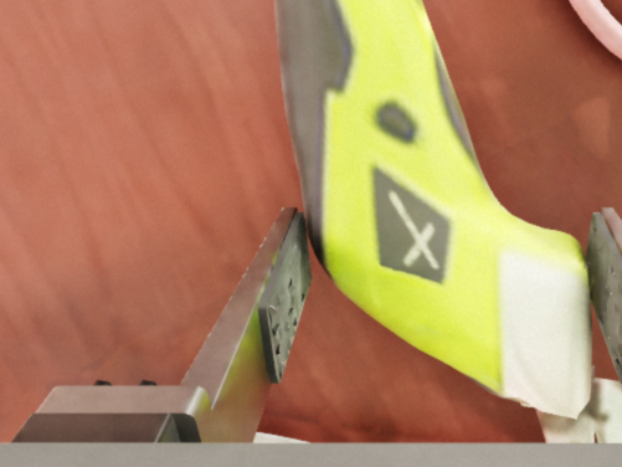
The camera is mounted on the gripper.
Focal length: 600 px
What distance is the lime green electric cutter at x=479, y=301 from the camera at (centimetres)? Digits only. 15.4
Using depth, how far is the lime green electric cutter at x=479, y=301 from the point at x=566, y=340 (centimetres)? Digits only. 2.6
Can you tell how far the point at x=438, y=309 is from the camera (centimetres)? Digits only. 16.0
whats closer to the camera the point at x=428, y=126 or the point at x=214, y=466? point at x=214, y=466
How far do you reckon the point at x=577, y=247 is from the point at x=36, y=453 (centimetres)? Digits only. 13.1
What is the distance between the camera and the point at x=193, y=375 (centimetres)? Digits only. 12.3
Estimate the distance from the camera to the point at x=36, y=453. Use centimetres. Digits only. 10.1
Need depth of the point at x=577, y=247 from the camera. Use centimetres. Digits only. 16.0
